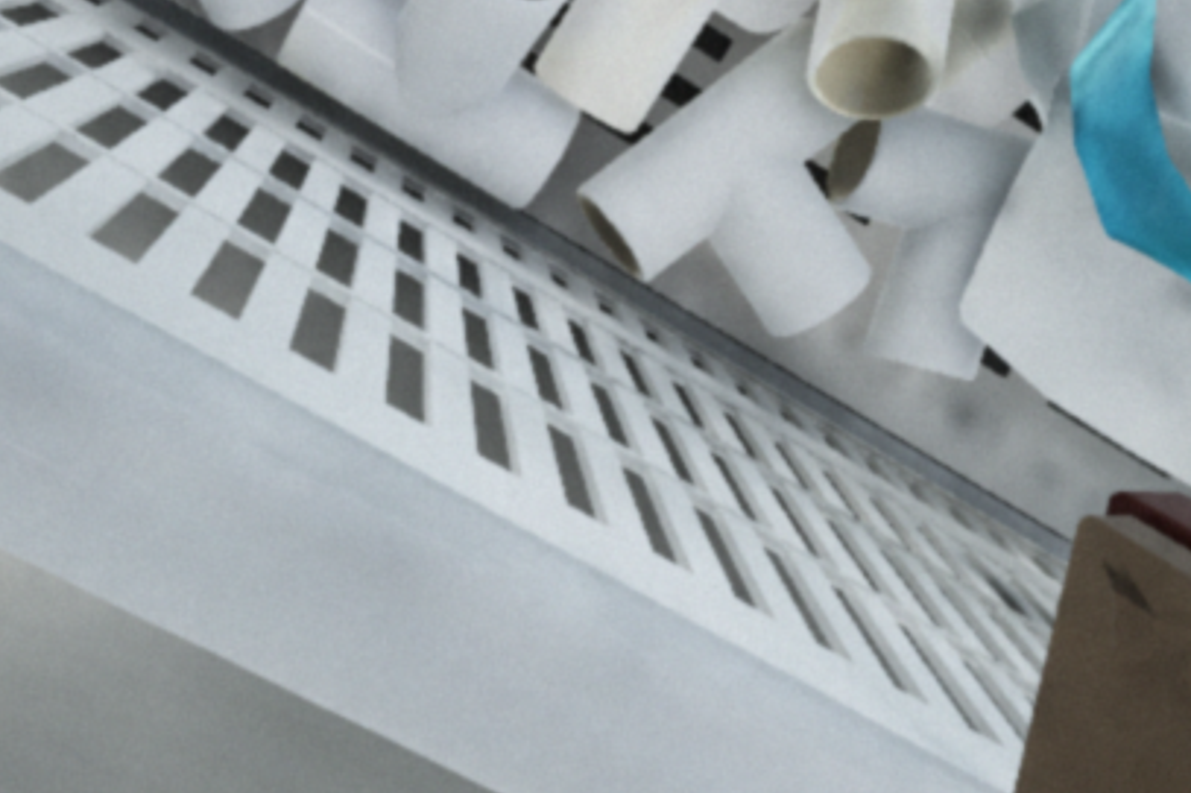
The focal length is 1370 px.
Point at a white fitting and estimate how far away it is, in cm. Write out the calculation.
Position in the image: (756, 156)
Edge pixels: (687, 103), (845, 306)
Size in pixels = √((845 − 687)² + (306 − 103)²) = 257 px
Real size ≈ 4.0 cm
Distance = focal length × real size ÷ size in pixels = 1370 × 4.0 ÷ 257 = 21.3 cm
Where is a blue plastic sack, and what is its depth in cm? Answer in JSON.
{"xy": [1113, 68], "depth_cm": 15.4}
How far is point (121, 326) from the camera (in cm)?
9.3
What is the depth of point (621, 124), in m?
0.203
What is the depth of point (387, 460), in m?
0.100
